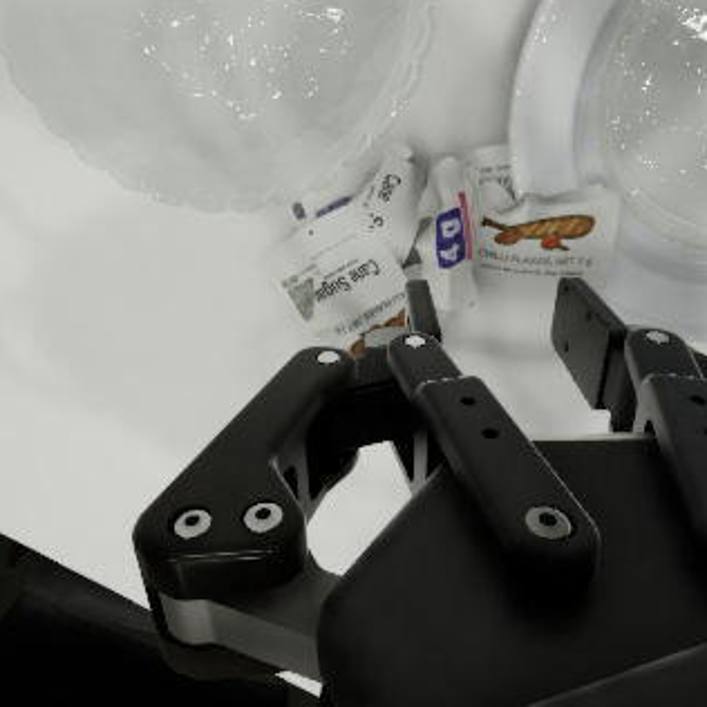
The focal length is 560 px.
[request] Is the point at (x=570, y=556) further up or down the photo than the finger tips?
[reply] down
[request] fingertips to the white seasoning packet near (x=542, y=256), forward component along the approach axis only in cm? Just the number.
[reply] 5.7
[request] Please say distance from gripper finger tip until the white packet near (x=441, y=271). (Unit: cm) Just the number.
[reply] 4.2
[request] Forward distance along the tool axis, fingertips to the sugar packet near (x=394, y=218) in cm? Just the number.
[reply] 5.5
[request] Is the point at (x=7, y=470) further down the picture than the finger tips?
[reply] yes
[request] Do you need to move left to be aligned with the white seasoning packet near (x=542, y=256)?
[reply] no
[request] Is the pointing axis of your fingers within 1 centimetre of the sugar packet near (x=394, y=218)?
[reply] no
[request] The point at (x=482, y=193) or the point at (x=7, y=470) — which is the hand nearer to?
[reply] point at (x=482, y=193)
